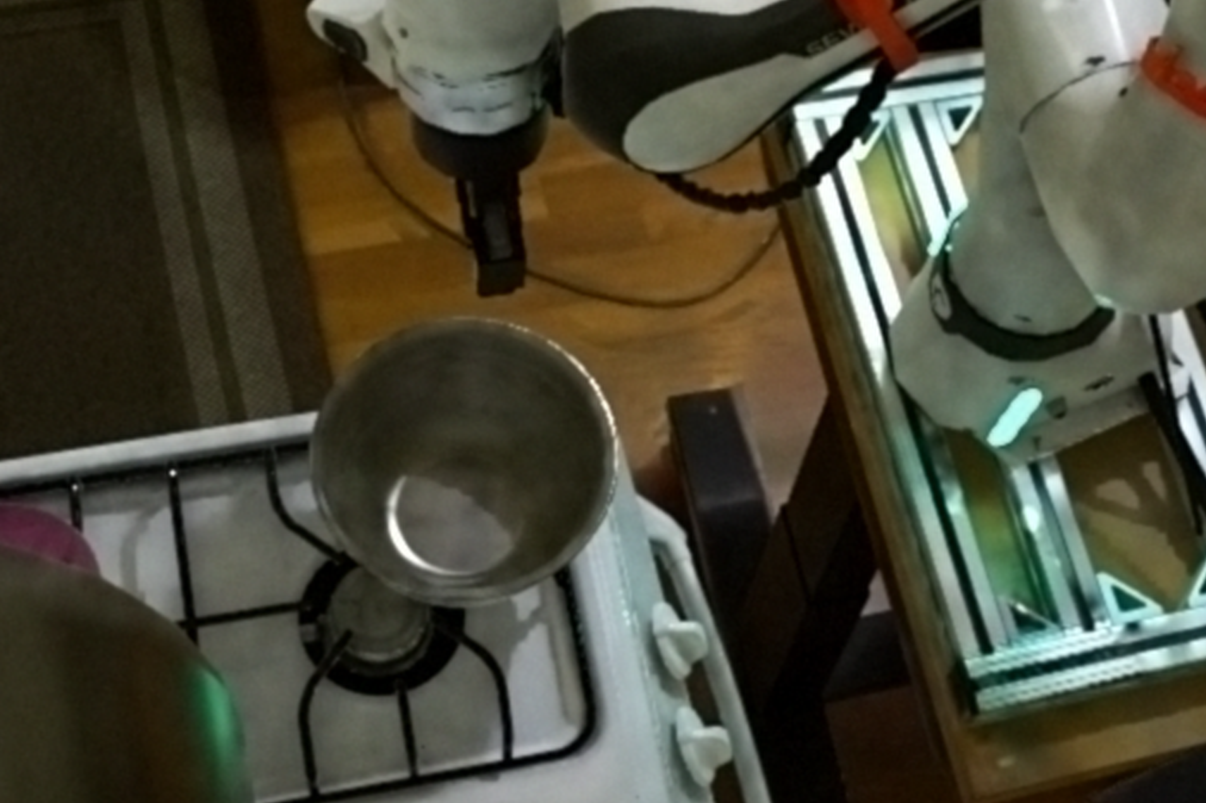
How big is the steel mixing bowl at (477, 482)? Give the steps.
Physical size ≈ 17.7 cm
Opposite edges: (358, 564), (569, 353)
Size in pixels = √((569 − 358)² + (564 − 353)²) = 298 px
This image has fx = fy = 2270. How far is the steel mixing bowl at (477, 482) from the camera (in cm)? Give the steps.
Distance from the camera = focal length × physical size ÷ size in pixels = 2270 × 17.7 ÷ 298 = 134.8 cm
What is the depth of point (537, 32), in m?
1.126
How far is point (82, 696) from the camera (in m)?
0.359
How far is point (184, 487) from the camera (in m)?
1.424
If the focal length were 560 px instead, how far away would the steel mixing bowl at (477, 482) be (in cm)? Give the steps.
Distance from the camera = focal length × physical size ÷ size in pixels = 560 × 17.7 ÷ 298 = 33.3 cm
